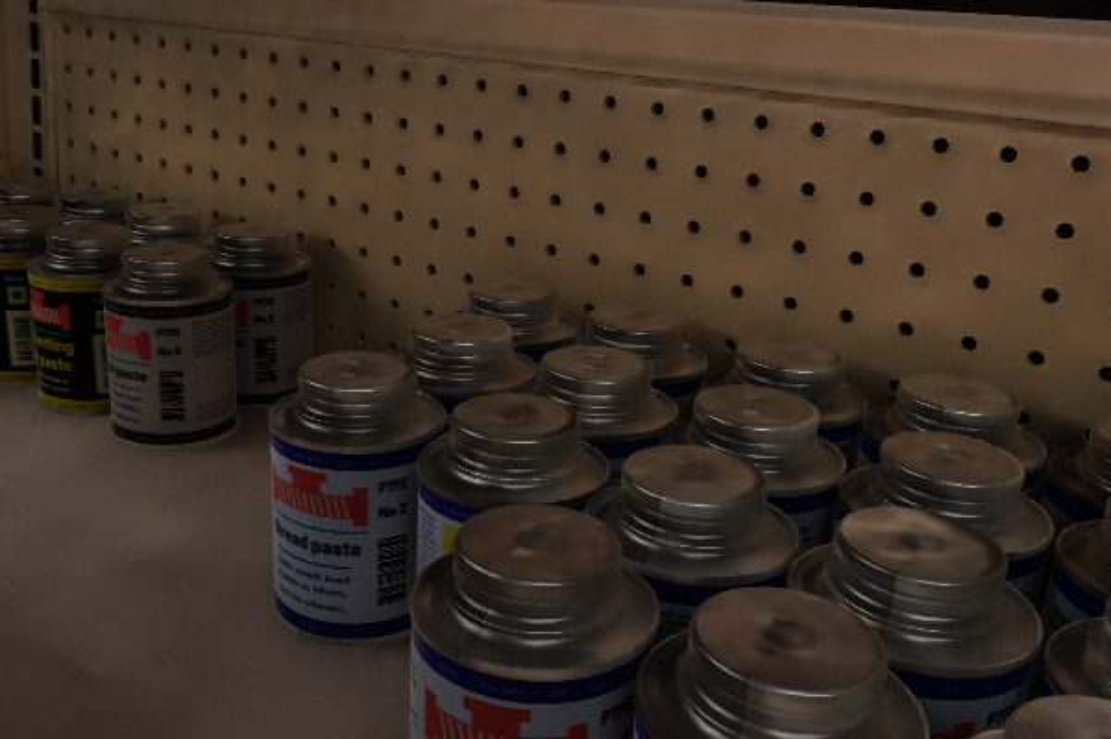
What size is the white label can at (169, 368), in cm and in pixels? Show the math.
Actual span ~ 10.9 cm
Edges: (166, 242), (171, 450)
Apparent span = sqrt((171 - 166)**2 + (450 - 242)**2) = 208 px
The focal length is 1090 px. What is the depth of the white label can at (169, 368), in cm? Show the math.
Distance = focal length * actual span / apparent span = 1090 * 10.9 / 208 = 57.1 cm
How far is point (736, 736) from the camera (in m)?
0.23
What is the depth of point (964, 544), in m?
0.29
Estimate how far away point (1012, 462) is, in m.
0.35
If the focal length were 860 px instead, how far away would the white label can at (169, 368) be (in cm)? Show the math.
Distance = focal length * actual span / apparent span = 860 * 10.9 / 208 = 45.1 cm
